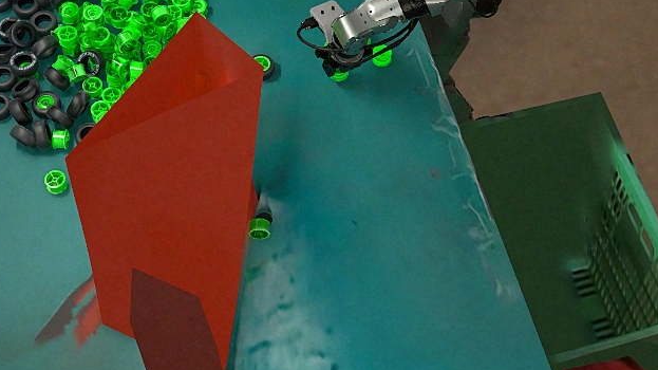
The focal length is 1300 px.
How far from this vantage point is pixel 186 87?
205.2 cm

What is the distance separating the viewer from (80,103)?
2.21 m

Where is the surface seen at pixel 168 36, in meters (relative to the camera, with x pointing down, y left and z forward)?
(-0.263, 0.284, 2.309)

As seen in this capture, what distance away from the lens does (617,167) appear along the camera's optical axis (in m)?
2.60

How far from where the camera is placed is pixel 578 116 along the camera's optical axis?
2.67 metres

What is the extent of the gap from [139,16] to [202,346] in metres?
0.77

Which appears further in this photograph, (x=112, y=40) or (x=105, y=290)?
(x=112, y=40)

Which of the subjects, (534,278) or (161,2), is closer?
(161,2)

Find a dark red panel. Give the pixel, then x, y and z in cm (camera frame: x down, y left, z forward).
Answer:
(154, 313), at (17.5, 23.8, 178.7)

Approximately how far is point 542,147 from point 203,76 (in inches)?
37.29

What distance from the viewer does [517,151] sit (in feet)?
8.93

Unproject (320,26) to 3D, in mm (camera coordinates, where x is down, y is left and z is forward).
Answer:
(-265, 14, 2173)

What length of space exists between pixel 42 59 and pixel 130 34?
18.1 centimetres

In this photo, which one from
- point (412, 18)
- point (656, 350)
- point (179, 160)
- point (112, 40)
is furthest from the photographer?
point (656, 350)

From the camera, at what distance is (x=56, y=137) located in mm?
2195

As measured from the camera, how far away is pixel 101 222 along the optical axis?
1.94m

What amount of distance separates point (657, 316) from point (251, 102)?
1.05 meters

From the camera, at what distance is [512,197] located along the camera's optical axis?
2878 millimetres
